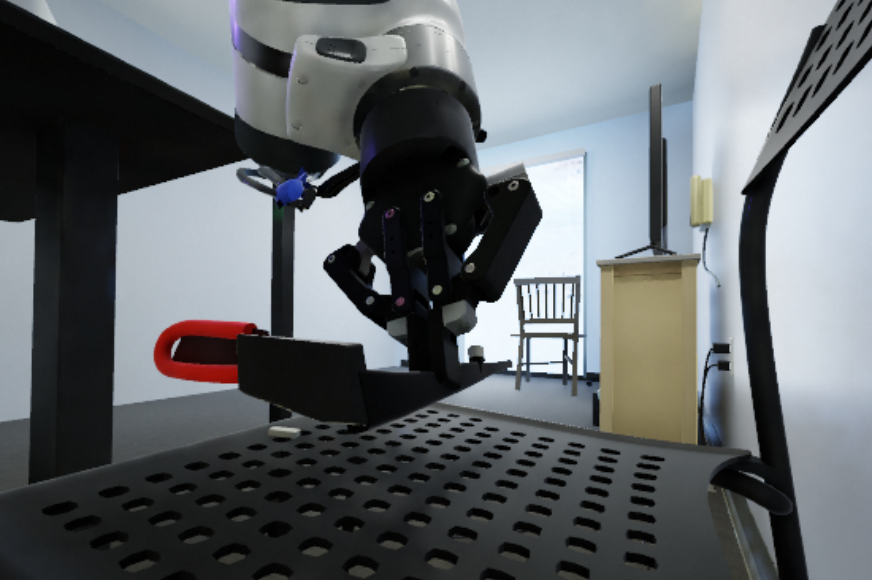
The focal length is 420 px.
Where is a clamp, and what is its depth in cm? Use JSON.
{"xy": [324, 390], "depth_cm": 13.4}
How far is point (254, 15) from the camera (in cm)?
27.3
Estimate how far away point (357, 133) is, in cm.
29.0
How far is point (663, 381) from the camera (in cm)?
142.2
